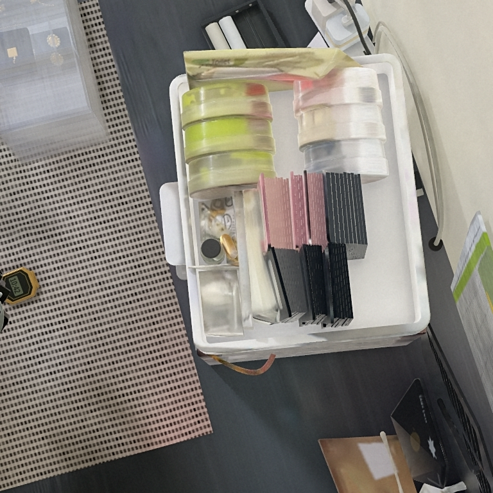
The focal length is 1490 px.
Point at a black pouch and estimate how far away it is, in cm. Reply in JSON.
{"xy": [414, 431], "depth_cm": 133.3}
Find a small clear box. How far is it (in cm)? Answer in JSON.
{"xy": [223, 282], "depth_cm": 125.0}
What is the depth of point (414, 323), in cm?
124.6
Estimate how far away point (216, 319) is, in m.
1.247
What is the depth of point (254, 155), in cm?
123.4
